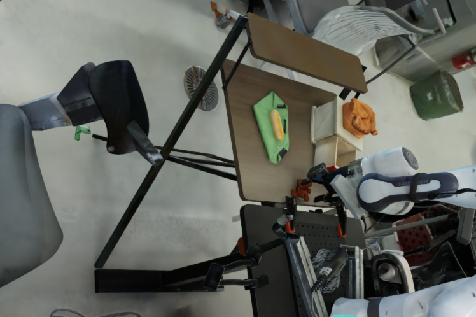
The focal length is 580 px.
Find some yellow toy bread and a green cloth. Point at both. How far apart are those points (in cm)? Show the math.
Yellow toy bread: at (277, 121), depth ≈ 182.2 cm
Green cloth: at (266, 128), depth ≈ 179.9 cm
Gap in the image plane ≈ 4.2 cm
Depth gap = 182.2 − 179.9 = 2.3 cm
Distance = √(gap in the image plane² + depth gap²) = √(4.2² + 2.3²) = 4.8 cm
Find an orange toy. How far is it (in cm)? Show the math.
Pixel: (355, 118)
Opposite edges: (356, 98), (361, 137)
Apparent size = √((361 − 356)² + (137 − 98)²) = 39 px
Actual size ≈ 13.6 cm
Depth = focal length × actual size / apparent size = 580 × 13.6 / 39 = 202.3 cm
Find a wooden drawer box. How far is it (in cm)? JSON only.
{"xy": [329, 114], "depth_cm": 197.6}
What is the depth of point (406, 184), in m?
1.44
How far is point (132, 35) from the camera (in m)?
2.57
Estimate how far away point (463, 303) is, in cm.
134.0
